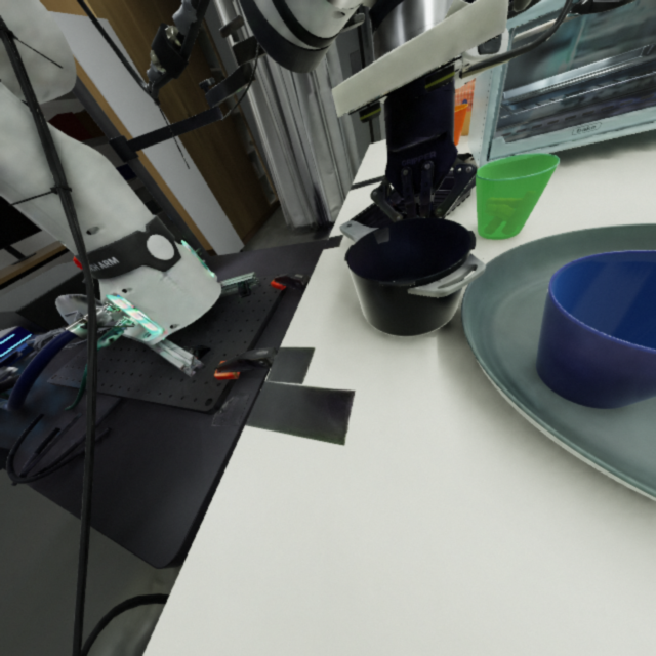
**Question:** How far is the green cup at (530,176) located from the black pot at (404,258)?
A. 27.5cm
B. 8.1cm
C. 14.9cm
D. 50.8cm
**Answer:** C

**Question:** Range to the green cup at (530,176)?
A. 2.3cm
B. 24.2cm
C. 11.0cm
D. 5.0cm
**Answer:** B

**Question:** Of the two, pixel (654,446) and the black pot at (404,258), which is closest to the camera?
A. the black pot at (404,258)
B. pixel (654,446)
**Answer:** B

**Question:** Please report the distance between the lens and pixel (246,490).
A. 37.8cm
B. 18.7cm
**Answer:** B

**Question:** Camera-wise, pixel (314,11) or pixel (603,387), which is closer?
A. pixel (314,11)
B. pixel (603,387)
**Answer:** B

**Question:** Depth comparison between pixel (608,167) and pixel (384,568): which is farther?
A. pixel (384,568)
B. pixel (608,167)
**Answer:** B

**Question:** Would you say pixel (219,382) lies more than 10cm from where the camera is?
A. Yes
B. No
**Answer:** A

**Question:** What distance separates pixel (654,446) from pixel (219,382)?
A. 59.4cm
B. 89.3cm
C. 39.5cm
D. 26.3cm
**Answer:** C

